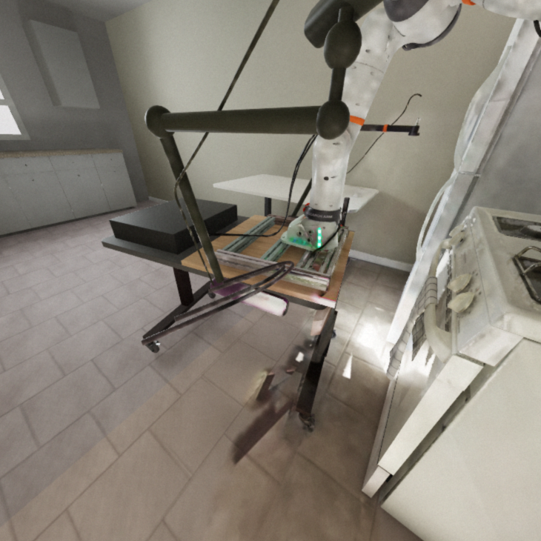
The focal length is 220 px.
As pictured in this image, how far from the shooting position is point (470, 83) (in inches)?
59.39

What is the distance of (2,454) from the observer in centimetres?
90.7

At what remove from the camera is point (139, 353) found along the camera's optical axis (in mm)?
1335

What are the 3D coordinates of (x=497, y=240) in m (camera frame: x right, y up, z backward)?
(0.598, 0.081, -0.599)

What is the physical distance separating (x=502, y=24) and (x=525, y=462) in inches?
88.23

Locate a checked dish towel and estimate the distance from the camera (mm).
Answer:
(431, 294), 612 mm

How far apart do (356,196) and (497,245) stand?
51.04 inches

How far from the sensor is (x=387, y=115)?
1815mm

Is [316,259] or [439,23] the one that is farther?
[316,259]

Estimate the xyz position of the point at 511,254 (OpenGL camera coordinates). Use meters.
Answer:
(0.580, 0.040, -0.548)

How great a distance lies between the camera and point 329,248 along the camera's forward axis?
0.835 meters

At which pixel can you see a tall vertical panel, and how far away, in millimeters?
[504,97], 754 millimeters

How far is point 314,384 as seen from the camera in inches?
42.43

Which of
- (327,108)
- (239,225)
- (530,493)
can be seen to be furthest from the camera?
(239,225)

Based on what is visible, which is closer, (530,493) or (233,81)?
(233,81)

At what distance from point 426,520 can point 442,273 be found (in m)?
0.790

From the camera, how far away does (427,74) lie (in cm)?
159.9

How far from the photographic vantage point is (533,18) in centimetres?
40.6

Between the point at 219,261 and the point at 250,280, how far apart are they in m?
0.155
